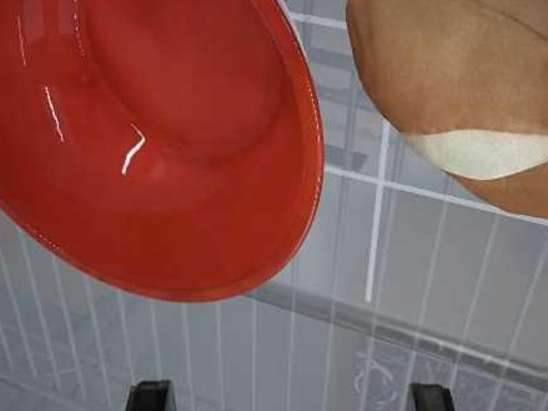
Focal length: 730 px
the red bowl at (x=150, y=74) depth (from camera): 28.8 cm
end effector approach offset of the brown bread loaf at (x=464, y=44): 8.2 cm
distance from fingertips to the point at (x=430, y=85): 9.1 cm
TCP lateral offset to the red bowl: left 5.5 cm
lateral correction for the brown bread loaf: right 4.4 cm
